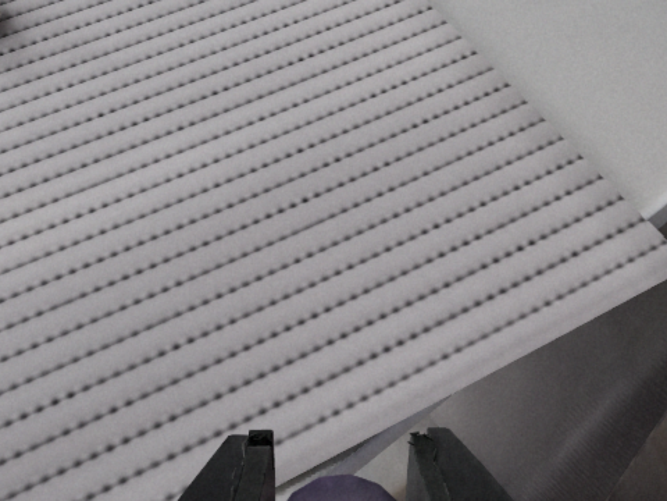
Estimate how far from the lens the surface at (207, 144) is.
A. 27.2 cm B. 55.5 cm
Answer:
A
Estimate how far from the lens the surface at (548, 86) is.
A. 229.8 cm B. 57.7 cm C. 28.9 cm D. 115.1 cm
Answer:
C
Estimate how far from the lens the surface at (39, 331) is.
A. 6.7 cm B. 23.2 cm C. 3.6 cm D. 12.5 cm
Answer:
B
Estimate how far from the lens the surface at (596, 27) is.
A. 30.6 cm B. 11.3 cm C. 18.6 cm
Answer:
A
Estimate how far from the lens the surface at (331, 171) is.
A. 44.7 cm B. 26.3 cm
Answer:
B
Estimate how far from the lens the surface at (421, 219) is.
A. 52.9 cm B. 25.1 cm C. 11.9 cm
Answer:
B
